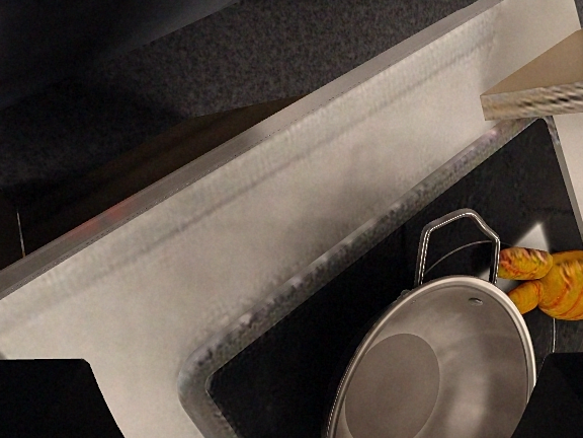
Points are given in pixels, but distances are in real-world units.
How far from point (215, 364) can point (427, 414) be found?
9.6 centimetres

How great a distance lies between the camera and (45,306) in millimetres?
143

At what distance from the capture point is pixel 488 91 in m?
0.208

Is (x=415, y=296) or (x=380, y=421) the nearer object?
(x=415, y=296)

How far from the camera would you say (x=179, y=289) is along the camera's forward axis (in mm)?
159

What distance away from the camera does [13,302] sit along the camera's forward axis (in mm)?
139

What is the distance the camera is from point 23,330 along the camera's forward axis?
141 millimetres

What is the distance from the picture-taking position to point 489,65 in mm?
210

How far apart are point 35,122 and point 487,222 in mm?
663

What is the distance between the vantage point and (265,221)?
0.170m

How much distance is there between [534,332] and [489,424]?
0.181ft

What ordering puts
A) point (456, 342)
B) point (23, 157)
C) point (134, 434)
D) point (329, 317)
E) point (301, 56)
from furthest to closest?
point (301, 56)
point (23, 157)
point (456, 342)
point (329, 317)
point (134, 434)

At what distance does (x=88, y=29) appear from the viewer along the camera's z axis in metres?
0.391

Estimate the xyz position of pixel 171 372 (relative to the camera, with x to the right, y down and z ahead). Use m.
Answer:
(-0.036, 0.047, 0.161)

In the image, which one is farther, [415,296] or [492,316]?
[492,316]

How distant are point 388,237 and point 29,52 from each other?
30.2 cm

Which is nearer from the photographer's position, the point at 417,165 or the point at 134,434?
the point at 134,434

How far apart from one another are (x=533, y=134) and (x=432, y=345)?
4.04 inches

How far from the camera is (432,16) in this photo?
998 mm

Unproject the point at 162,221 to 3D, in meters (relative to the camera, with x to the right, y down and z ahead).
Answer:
(-0.038, 0.001, 0.155)

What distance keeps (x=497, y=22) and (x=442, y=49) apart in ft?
0.109

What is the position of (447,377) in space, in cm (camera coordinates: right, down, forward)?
(6.4, 6.5, 20.8)

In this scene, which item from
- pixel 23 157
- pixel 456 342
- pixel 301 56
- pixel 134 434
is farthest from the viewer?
pixel 301 56
